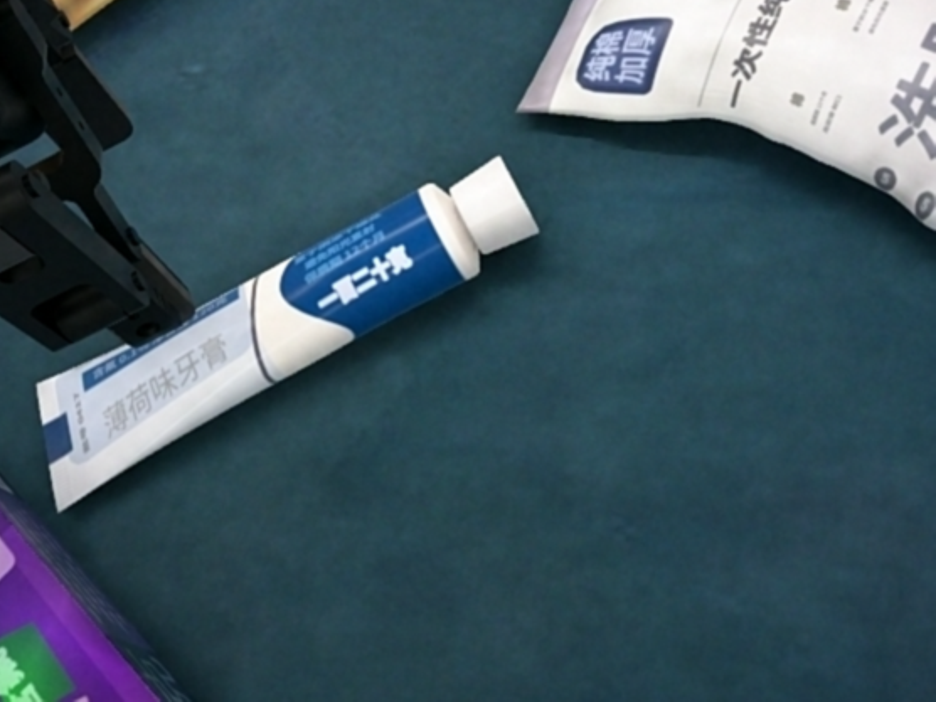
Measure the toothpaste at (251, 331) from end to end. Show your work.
Real span ≈ 17.7 cm
Opposite edges: (47, 448), (459, 214)
Span in the image = sqrt((459 - 47)^2 + (448 - 214)^2) = 474 px
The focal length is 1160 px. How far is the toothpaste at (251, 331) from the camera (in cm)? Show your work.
Depth = focal length * real span / span in the image = 1160 * 17.7 / 474 = 43.3 cm
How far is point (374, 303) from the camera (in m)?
0.400
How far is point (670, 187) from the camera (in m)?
0.418
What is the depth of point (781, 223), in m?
0.401
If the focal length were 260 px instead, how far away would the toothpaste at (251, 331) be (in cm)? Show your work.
Depth = focal length * real span / span in the image = 260 * 17.7 / 474 = 9.7 cm
